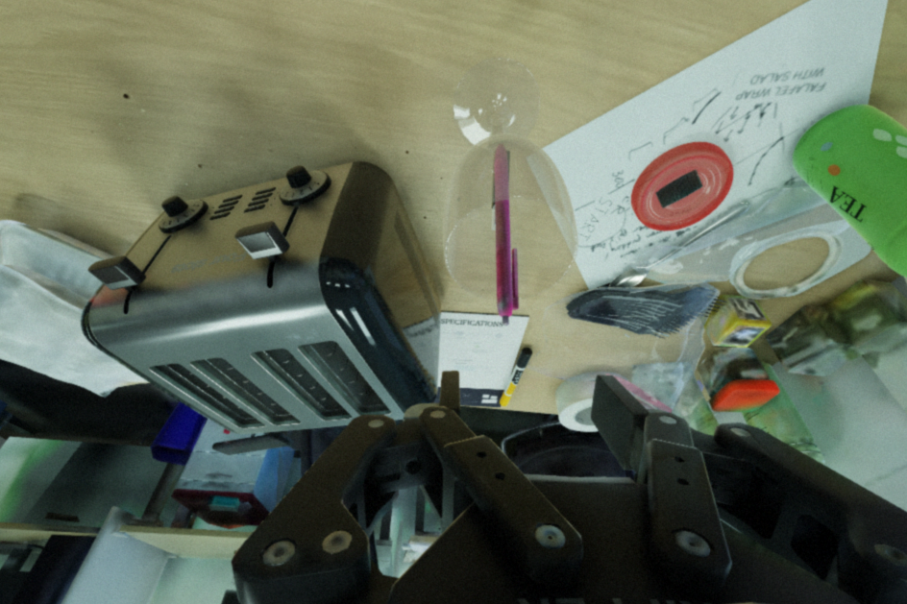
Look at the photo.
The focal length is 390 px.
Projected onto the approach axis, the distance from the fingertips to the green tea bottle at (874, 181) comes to 0.17 m.
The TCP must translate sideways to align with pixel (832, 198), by 0.30 m right.
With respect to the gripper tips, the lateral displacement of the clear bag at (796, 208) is 0.33 m right.
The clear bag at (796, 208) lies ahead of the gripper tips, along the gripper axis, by 0.28 m.
